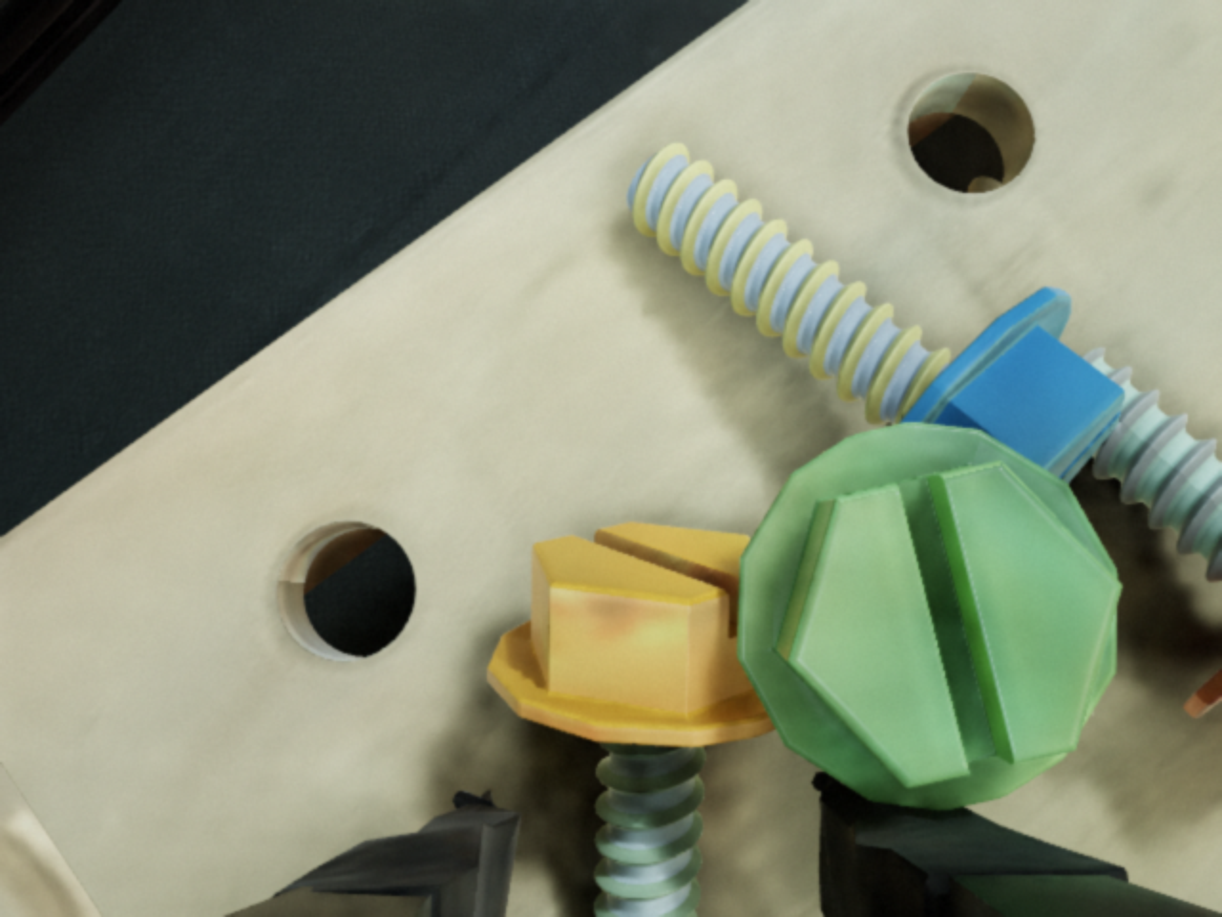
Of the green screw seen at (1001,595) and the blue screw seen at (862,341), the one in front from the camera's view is the green screw.
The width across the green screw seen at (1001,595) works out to 3.1 cm.
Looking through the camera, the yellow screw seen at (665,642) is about 10.9 cm away.
